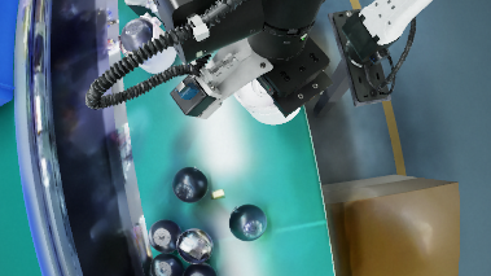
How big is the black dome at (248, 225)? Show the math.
True size ≈ 7.0 cm
Opposite edges: (248, 203), (248, 240)
Apparent size = 240 - 203 = 37 px
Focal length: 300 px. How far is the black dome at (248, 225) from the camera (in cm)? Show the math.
Depth = focal length * true size / apparent size = 300 * 7.0 / 37 = 56.8 cm
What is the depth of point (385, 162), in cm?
125.4
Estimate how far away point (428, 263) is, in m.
0.705
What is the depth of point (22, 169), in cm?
39.4
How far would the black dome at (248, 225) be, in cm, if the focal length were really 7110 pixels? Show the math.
Depth = focal length * true size / apparent size = 7110 * 7.0 / 37 = 1345.1 cm
